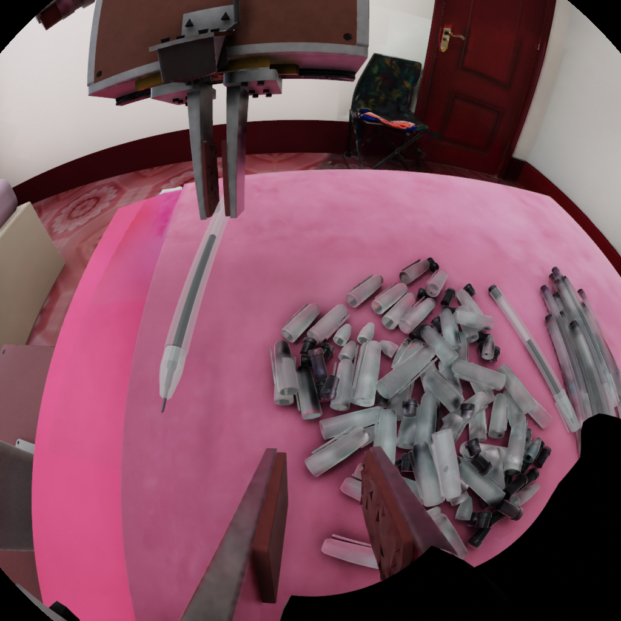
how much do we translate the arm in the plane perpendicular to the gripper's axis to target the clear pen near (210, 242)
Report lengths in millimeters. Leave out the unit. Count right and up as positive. [-53, 89]
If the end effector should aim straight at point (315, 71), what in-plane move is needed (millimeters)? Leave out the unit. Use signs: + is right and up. [-2, 187]
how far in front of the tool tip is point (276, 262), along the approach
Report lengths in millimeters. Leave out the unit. 135
